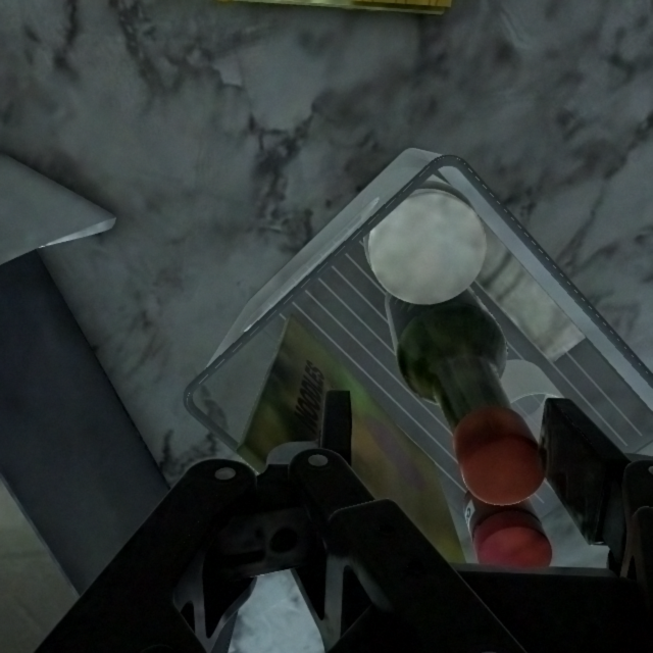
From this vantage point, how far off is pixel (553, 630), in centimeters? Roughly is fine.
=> About 8 centimeters.
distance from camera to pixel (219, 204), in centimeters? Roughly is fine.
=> About 33 centimeters.
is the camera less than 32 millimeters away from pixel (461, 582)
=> No.
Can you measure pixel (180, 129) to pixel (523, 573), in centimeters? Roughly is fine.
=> About 29 centimeters.
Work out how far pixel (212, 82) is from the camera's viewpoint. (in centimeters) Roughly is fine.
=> About 31 centimeters.
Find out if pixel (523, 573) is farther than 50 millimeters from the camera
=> Yes.
